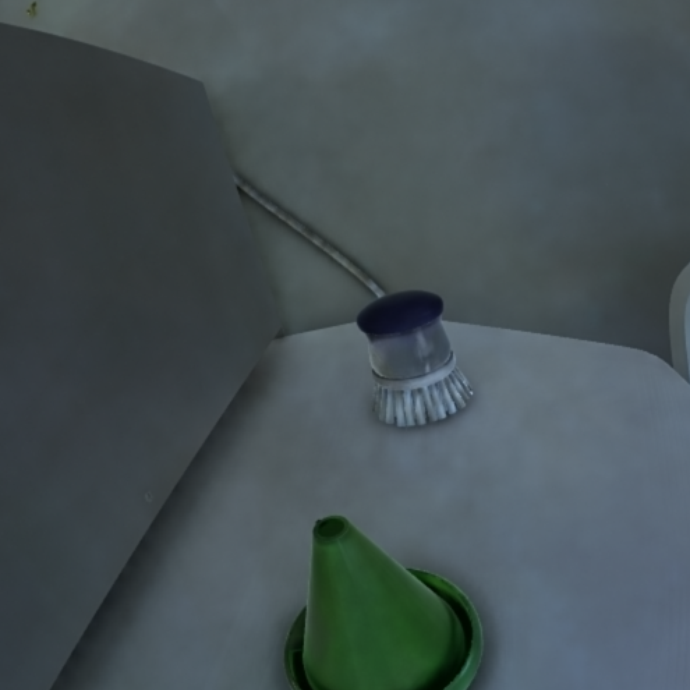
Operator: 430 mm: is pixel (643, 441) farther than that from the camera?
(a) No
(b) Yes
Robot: (a)
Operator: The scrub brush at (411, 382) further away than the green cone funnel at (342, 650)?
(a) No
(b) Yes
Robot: (b)
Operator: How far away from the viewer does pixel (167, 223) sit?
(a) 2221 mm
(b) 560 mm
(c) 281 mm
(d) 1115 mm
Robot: (c)
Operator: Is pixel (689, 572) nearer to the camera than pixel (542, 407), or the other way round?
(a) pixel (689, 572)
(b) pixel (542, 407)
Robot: (a)
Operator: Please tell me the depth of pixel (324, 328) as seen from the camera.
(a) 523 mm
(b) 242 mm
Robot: (a)
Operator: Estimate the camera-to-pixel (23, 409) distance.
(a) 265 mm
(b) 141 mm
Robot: (b)
